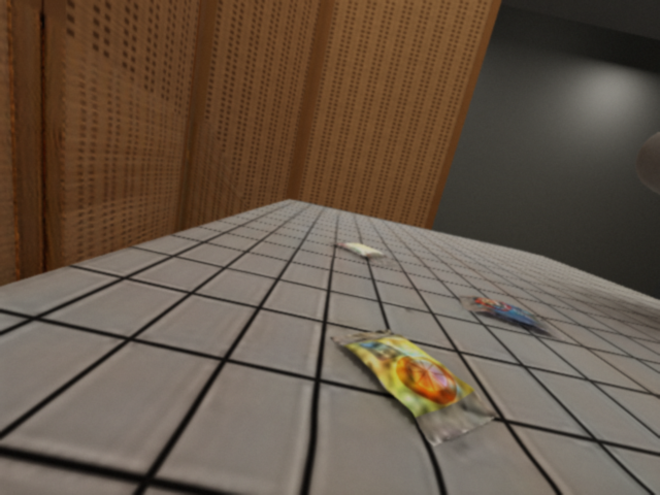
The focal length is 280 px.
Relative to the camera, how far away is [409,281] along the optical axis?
0.273 m

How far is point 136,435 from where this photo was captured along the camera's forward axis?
7.7cm

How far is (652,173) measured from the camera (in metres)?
0.351

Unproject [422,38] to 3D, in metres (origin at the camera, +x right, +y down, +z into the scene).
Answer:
(0.376, -0.852, 1.157)

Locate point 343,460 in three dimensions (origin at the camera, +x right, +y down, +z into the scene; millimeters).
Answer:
(4, 62, 82)

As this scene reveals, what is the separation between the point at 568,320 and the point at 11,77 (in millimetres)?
642

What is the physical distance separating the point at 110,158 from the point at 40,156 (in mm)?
145

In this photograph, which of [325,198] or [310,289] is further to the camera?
[325,198]

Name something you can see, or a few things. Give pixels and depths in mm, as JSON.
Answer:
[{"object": "white wrapped candy", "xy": [362, 251], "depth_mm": 323}, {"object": "yellow wrapped candy", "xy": [426, 397], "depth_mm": 109}, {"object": "blue wrapped candy", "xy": [512, 309], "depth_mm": 227}]

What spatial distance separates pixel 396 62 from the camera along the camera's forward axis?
1.175m

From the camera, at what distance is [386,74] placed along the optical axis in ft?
3.889

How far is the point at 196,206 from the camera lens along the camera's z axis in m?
0.924

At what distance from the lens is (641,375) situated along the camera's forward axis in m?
0.181

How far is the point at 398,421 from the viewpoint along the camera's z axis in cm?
10.2

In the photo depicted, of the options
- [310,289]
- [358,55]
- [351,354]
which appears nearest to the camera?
[351,354]

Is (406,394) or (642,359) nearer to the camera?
(406,394)

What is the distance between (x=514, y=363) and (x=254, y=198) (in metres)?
1.070

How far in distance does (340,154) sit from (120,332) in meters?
1.234
